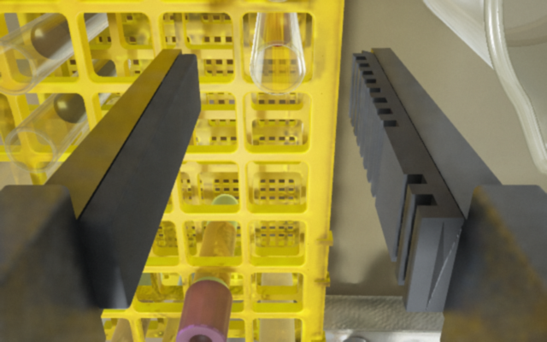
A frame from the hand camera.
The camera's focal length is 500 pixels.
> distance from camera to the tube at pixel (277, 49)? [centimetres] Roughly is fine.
Around 14 cm.
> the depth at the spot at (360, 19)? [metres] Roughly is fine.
Roughly 0.18 m from the viewpoint.
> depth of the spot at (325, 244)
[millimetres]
Close to 152 mm.
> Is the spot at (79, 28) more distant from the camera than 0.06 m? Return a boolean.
true
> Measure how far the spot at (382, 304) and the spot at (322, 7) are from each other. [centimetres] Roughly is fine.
Around 17 cm.
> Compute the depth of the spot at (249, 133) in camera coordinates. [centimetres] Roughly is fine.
The camera is 17 cm from the spot at (249, 133).
